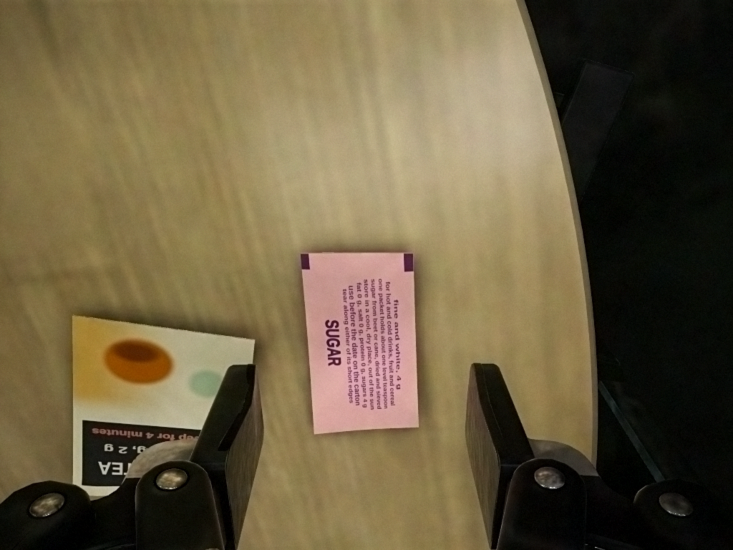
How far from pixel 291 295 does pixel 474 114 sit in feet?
0.251

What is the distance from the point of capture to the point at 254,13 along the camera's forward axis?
16.5cm

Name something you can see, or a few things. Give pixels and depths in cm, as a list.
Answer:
- pink packet (361, 326): 19.5 cm

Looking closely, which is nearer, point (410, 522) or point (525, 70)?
point (525, 70)

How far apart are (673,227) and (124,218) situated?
3.049 feet

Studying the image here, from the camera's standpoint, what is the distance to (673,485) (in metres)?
0.104

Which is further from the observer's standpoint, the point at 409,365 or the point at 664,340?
the point at 664,340

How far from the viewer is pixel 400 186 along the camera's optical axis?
18.3 centimetres

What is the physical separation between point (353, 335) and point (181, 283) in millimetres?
55

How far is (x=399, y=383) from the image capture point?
0.665ft

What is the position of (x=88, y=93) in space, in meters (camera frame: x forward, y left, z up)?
(0.172, 0.076, 0.050)

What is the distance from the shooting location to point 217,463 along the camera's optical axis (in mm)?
115

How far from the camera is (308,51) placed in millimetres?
169

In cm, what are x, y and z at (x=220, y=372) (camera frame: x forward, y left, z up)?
(20.1, 4.7, -3.1)

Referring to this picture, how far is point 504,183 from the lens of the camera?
0.183 metres

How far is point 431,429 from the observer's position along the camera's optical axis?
0.707 ft

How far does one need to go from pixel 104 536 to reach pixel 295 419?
11.4 cm

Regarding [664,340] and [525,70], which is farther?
[664,340]
